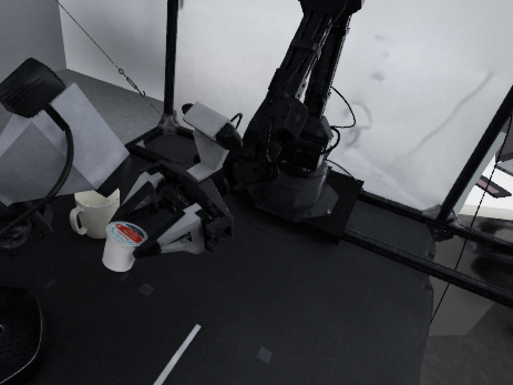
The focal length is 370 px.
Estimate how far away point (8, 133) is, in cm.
20.2
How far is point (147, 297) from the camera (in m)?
0.607
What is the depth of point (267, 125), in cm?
50.8
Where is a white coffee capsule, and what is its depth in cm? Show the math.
Pixel: (125, 245)
Edge pixels: (121, 271), (128, 222)
Size in the image = sqrt((128 - 121)^2 + (271 - 222)^2) = 49 px
True size ≈ 6.1 cm
Depth = focal length * true size / size in the image = 370 * 6.1 / 49 = 46.1 cm
